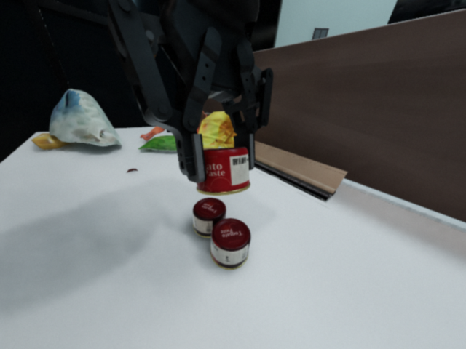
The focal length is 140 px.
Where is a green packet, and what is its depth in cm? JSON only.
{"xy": [170, 139], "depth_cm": 49.6}
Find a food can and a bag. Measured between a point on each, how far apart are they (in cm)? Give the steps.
Food can: pixel (225, 163), depth ~ 11.2 cm
Bag: pixel (77, 111), depth ~ 44.1 cm
Gap across the image ~ 51.2 cm
Depth gap = 44.1 - 11.2 = 32.9 cm
Total distance = sqrt(gap across the image**2 + depth gap**2) = sqrt(51.2**2 + 32.9**2) = 60.9 cm
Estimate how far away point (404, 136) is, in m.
0.29
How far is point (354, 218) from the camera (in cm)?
27.7
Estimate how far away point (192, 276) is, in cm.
16.6
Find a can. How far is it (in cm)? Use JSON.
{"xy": [217, 209], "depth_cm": 21.7}
